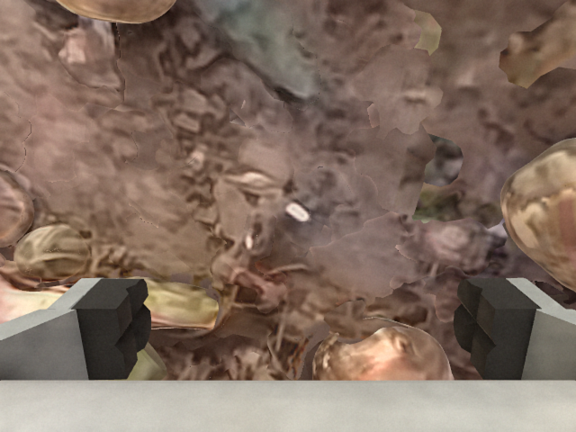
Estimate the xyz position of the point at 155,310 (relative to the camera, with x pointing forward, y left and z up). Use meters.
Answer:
(0.169, 0.057, -0.040)

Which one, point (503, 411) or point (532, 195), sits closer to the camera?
point (503, 411)

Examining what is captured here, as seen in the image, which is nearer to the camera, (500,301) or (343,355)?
(500,301)

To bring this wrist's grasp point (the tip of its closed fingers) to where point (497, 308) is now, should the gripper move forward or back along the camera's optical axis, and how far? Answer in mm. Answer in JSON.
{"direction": "back", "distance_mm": 20}

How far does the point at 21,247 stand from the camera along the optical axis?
6.49 inches

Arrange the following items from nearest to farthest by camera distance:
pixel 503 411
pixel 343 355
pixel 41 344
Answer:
1. pixel 503 411
2. pixel 41 344
3. pixel 343 355

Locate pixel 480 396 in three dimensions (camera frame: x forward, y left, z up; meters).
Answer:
(0.045, -0.022, -0.021)

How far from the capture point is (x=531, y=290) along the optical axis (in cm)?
8.9

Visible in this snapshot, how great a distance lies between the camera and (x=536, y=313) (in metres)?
0.081

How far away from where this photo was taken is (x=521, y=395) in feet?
0.150

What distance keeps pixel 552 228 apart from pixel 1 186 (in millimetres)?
193

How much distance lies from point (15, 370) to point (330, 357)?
0.115m

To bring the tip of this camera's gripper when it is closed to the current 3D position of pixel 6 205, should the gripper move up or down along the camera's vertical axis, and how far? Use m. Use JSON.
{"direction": "up", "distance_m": 0.026}

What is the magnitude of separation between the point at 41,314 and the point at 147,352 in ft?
0.195

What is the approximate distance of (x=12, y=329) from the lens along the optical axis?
73 millimetres

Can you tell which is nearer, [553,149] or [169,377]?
[553,149]

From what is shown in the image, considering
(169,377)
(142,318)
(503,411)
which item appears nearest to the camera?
(503,411)

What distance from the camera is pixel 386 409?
4.3 cm

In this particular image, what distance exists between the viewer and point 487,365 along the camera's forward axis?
0.281 ft

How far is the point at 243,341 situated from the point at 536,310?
14.7cm

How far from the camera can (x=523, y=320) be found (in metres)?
0.082

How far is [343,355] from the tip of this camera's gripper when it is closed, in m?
0.068

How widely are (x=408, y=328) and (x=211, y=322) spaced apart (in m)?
0.085

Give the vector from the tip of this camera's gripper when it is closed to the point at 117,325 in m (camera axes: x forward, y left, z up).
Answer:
(-0.019, 0.039, -0.001)

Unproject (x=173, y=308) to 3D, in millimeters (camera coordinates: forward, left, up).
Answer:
(171, 50, -40)

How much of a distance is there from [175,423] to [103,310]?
48 mm

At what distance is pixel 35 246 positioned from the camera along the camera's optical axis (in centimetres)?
16.5
